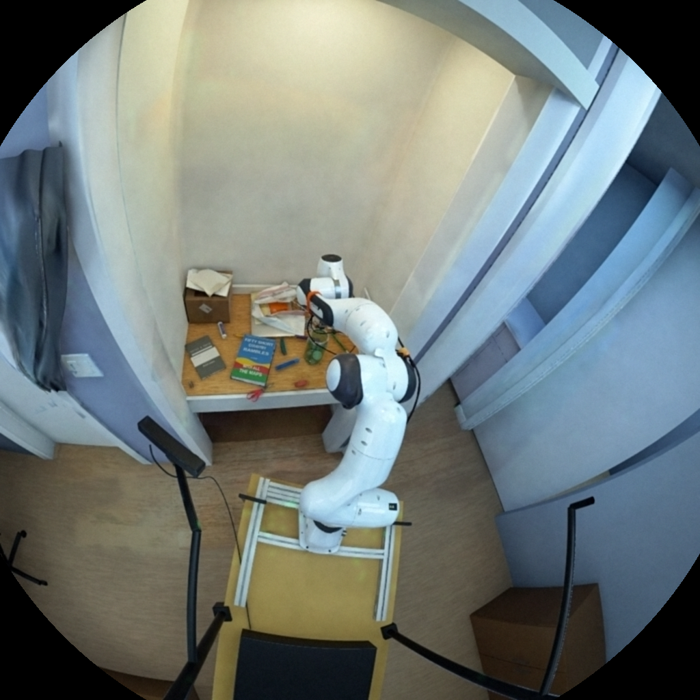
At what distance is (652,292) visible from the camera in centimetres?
81.7

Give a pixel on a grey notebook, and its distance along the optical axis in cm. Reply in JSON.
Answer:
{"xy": [206, 358], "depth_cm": 113.8}

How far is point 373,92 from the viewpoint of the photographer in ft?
2.428

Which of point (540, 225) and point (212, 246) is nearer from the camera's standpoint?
point (540, 225)

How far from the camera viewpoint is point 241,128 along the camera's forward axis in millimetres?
758

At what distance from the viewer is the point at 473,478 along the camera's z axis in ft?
6.381

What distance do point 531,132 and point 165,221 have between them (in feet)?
3.387

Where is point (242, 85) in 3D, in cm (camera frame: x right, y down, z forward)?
(-37.9, -93.0, 61.4)

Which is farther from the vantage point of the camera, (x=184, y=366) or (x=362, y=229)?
(x=362, y=229)

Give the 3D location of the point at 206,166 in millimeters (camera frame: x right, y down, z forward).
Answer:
(-568, -728, 838)

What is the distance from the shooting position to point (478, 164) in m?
0.495

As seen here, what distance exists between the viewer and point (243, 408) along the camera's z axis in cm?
119.1

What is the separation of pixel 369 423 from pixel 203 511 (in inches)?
57.36

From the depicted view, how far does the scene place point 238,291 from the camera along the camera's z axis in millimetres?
1410

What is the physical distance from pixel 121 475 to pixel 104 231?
169.8cm

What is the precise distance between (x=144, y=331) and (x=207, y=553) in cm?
139.3

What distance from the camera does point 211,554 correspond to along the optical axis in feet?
3.857

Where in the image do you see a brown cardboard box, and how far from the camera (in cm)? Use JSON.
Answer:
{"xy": [206, 306], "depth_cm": 116.4}

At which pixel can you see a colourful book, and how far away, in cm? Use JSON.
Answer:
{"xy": [248, 364], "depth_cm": 116.1}

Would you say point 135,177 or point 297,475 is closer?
point 135,177
